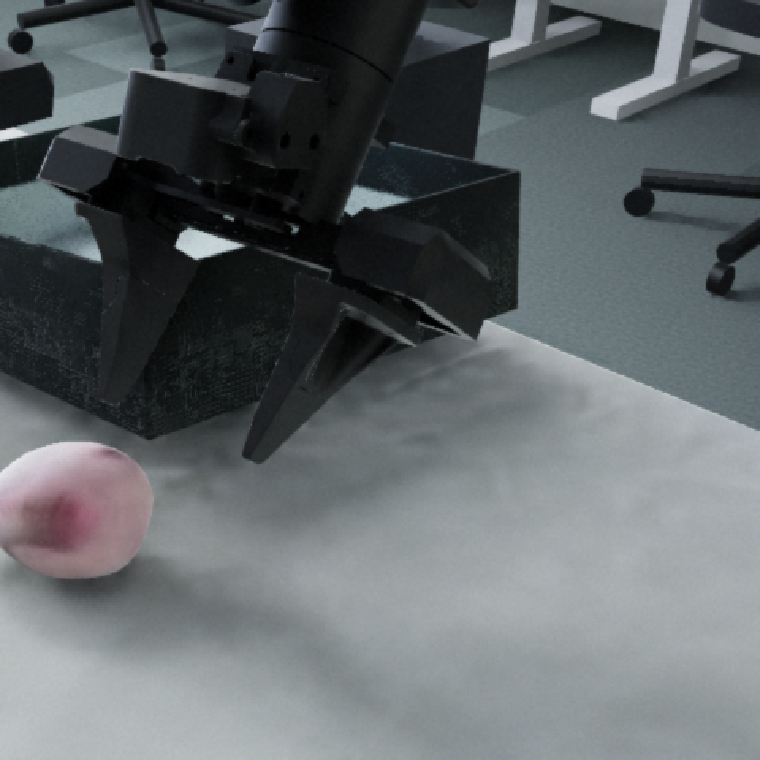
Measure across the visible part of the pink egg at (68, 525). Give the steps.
True size ≈ 5.4 cm
Endpoints: (68, 442), (68, 579)
Size in pixels = 579 − 442 = 137 px
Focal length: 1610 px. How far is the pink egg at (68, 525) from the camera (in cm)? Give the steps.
Distance = focal length × true size / size in pixels = 1610 × 5.4 / 137 = 63.5 cm
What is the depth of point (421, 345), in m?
0.860
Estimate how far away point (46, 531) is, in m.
0.614
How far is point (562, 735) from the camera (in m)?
0.582
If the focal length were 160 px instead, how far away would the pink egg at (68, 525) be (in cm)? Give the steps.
Distance = focal length × true size / size in pixels = 160 × 5.4 / 137 = 6.3 cm
